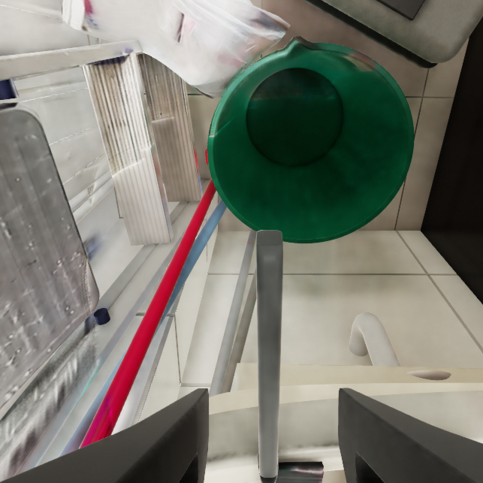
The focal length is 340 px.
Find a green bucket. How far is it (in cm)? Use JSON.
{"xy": [300, 119], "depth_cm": 95.8}
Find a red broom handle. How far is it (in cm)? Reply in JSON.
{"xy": [152, 320], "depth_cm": 43.5}
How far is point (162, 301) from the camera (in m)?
0.464
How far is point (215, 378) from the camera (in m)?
0.545
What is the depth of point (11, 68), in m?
0.298
